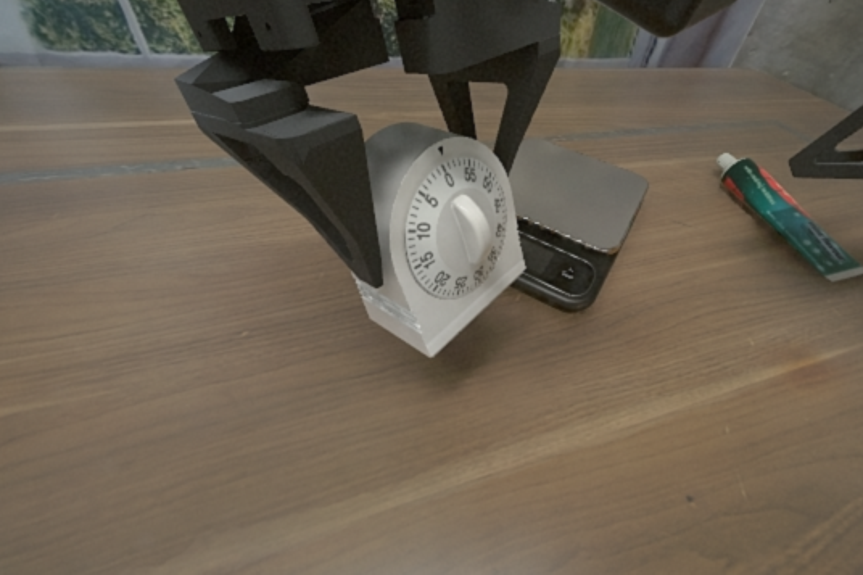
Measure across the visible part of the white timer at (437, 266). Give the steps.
Actual size ≈ 9.6 cm
Opposite edges: (428, 355), (453, 133)
Apparent size = sqrt((453 - 428)^2 + (355 - 133)^2) = 223 px
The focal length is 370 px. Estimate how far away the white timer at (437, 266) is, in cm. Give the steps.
Distance = focal length * actual size / apparent size = 370 * 9.6 / 223 = 15.9 cm
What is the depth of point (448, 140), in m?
0.147
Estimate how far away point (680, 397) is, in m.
0.252
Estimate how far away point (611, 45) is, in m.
0.710
